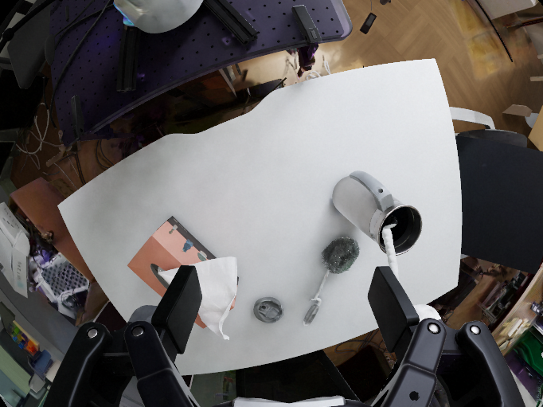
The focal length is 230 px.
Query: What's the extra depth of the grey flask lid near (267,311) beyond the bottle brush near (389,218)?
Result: 265 mm
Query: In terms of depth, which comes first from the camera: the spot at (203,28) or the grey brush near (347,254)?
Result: the spot at (203,28)
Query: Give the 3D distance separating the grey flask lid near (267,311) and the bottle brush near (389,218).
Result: 436 mm
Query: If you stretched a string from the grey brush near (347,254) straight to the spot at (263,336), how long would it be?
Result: 390 mm
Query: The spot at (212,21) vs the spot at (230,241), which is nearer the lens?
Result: the spot at (212,21)
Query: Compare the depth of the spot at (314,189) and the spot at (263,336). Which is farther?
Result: the spot at (263,336)
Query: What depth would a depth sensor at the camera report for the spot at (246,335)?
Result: 647 mm
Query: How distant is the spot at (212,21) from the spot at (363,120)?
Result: 391 mm
